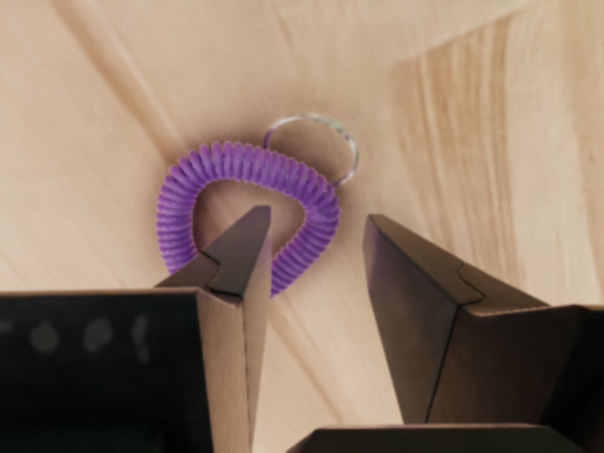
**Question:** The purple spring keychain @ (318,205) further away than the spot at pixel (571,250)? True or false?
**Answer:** False

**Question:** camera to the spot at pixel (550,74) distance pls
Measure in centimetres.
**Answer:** 11.1 cm

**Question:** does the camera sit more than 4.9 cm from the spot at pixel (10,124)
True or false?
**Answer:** True

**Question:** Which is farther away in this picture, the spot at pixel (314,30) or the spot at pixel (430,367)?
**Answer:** The spot at pixel (314,30)

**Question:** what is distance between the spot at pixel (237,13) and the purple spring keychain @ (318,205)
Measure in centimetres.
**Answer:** 5.0 cm

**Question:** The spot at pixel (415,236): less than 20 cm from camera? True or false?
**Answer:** True

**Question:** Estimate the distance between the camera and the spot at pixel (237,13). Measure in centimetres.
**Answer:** 10.1 cm

